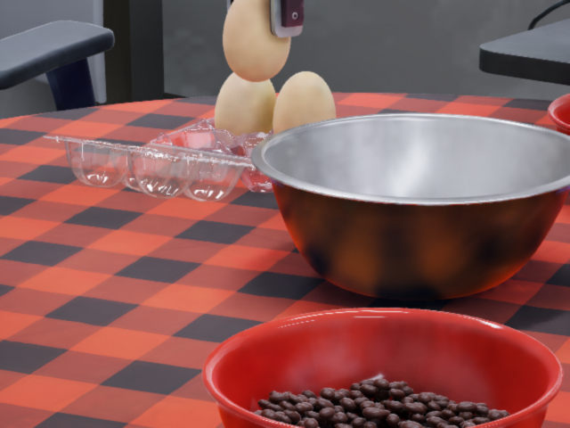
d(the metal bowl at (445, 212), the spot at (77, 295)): 23 cm
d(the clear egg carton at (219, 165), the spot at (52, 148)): 23 cm
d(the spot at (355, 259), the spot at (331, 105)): 29 cm
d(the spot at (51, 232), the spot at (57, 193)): 9 cm
